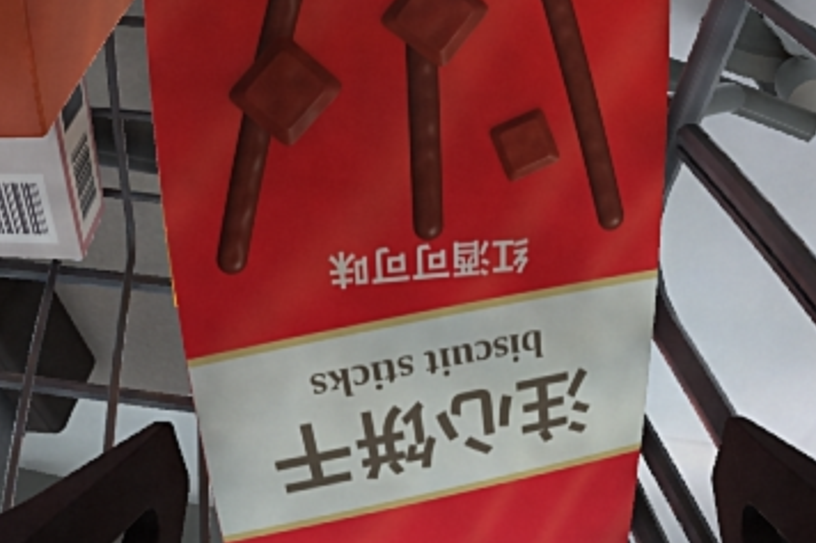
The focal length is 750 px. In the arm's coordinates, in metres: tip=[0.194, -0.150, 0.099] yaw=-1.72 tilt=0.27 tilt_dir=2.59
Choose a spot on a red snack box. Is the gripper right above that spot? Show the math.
Red snack box: pixel (411, 445)
Spot straight below the gripper: (455, 395)
Error right in the image: about -0.007 m
Error up in the image: about -0.007 m
Image right, in the arm's axes = (cos(yaw), sin(yaw)) = (cos(-1.72), sin(-1.72)) = (-0.149, -0.989)
Image up, in the arm's axes = (-sin(yaw), cos(yaw)) = (0.989, -0.149)
Move = error right * image right + error up * image up = -0.007 * (-0.149, -0.989) + (-0.007) * (0.989, -0.149) = (-0.006, 0.008) m
New position = tip + move = (0.194, -0.150) + (-0.006, 0.008) = (0.188, -0.142) m
Length of the move = sqrt((-0.006)^2 + 0.008^2) = 0.010 m
Lined up (within 0.02 m)? 0.010 < 0.02, so yes
